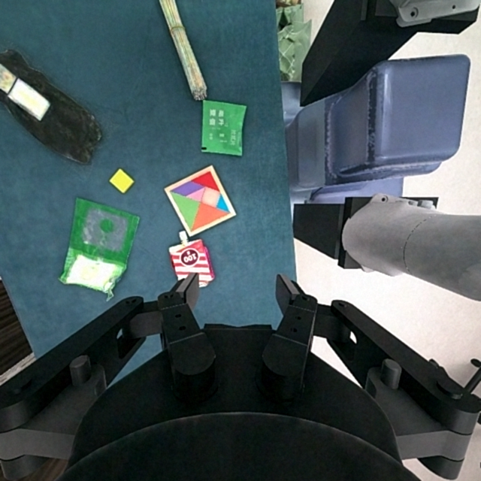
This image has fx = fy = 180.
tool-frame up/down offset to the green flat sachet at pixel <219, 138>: Up 204 millimetres.
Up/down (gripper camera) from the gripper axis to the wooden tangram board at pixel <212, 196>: Up.
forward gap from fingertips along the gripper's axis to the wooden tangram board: 283 millimetres.
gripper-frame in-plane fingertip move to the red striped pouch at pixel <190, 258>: Left 108 millimetres, then down 52 millimetres.
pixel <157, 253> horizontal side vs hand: Left.
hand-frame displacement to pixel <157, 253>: Left 193 millimetres, then down 48 millimetres, then forward 283 millimetres.
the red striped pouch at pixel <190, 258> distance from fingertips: 285 millimetres.
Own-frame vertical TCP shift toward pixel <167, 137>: Up.
